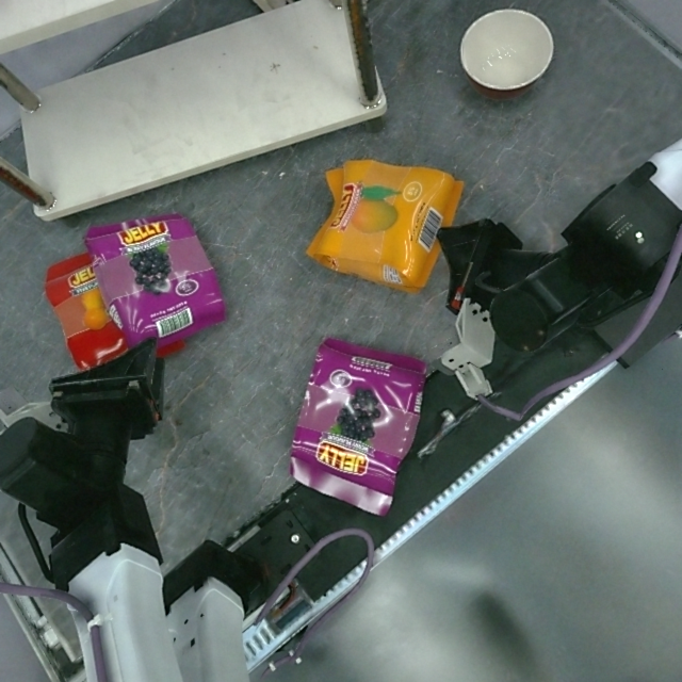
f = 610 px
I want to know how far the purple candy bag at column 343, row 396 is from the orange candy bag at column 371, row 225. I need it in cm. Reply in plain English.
roughly 20.5 centimeters

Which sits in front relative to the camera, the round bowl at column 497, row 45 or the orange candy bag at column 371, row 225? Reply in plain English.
Closer: the orange candy bag

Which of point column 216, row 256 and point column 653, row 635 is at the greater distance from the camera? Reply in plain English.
Farther: point column 216, row 256

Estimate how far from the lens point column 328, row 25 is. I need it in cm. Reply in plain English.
It's about 83.1 centimeters away.

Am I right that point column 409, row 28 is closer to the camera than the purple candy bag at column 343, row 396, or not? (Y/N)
N

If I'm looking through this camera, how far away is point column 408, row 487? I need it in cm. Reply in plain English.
Close to 75.0 centimeters.

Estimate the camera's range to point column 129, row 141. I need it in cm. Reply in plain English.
Estimated at 83.9 centimeters.

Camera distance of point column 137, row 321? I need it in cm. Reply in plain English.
Roughly 76.5 centimeters from the viewpoint.

